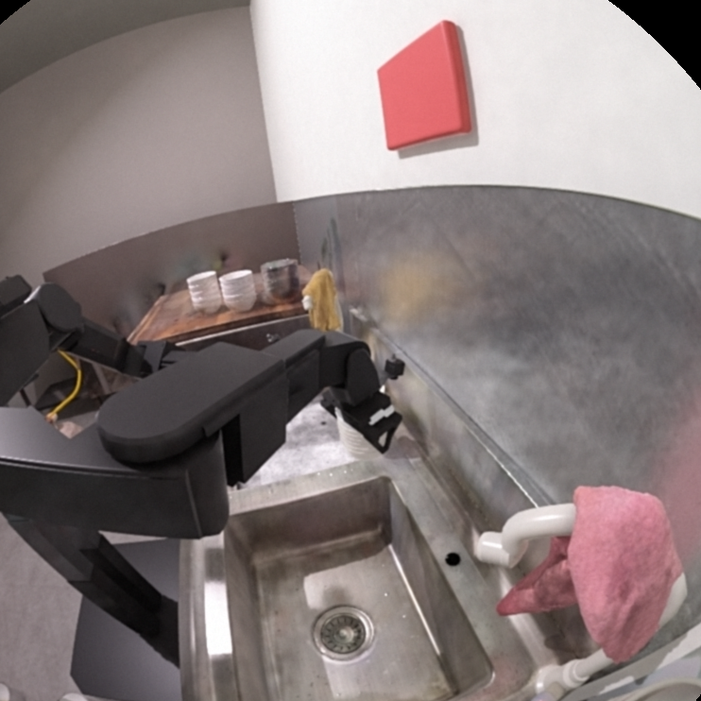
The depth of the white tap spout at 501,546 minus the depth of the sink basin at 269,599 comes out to -12.4 in.
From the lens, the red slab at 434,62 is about 12.8 in away.
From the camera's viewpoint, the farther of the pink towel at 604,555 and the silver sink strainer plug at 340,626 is the silver sink strainer plug.
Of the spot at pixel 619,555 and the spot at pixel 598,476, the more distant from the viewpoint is the spot at pixel 598,476.
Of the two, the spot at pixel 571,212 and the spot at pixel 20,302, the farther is the spot at pixel 20,302.
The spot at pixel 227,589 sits 14.5 in from the camera.
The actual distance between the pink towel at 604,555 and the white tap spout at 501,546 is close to 3.2 in.
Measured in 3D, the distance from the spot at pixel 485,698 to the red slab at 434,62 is 30.8 in.
